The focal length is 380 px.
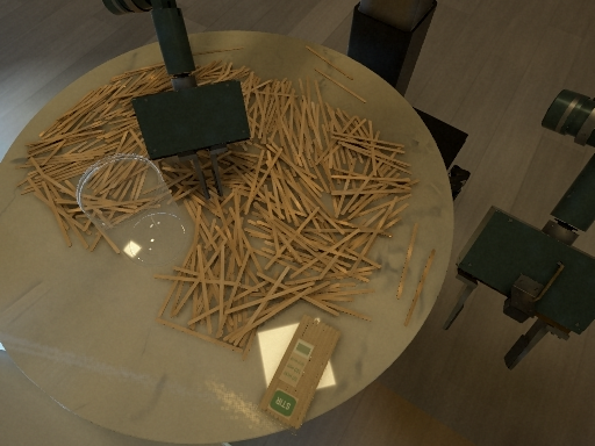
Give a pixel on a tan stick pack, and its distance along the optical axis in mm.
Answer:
(302, 367), 519 mm

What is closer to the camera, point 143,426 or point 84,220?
point 143,426

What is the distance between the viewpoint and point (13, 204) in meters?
0.64

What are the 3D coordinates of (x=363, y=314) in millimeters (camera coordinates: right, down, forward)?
(97, 135, 563)

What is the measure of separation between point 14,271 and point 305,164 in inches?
19.40

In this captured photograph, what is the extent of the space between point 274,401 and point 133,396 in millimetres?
190

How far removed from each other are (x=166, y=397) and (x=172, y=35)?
1.576 feet

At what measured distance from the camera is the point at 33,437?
1.225 feet

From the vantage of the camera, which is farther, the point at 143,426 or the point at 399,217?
the point at 399,217

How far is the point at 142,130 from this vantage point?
527 millimetres

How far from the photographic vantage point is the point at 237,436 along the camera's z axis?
0.49 meters

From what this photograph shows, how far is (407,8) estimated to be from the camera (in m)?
0.74

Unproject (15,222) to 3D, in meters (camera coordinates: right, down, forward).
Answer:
(-0.461, -0.001, 0.621)

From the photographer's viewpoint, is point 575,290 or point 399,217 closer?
point 575,290

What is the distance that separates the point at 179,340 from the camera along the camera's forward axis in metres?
0.54

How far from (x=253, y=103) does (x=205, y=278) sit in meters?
0.36

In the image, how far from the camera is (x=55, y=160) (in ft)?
2.21

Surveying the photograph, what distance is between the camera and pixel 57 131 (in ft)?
2.32

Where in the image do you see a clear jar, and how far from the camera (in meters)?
(137, 218), 0.463 meters
